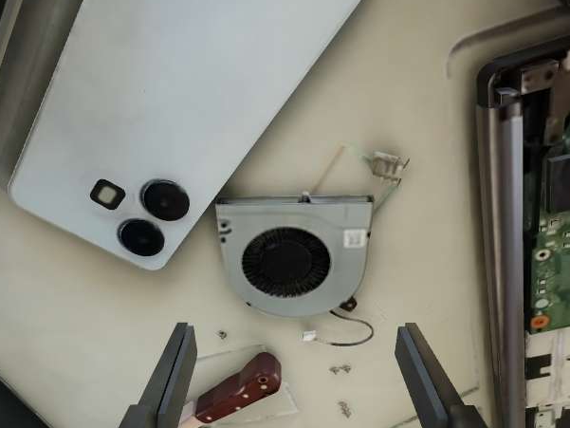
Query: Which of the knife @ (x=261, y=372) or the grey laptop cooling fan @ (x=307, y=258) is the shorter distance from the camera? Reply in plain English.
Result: The grey laptop cooling fan is nearer.
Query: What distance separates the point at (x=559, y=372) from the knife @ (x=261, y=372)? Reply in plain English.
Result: Around 0.176 m, point to point.
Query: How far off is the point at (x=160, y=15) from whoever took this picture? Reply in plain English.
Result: The depth is 0.132 m.
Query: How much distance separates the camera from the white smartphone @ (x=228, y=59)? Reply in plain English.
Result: Depth: 0.140 m.
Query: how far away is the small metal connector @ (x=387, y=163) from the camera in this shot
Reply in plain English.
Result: It's roughly 0.163 m from the lens.
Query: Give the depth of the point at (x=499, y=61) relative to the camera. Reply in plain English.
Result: It's 0.142 m away.
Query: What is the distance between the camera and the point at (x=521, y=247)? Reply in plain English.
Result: Its depth is about 0.173 m.
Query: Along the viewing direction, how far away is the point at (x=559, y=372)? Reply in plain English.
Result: 0.233 m, roughly.
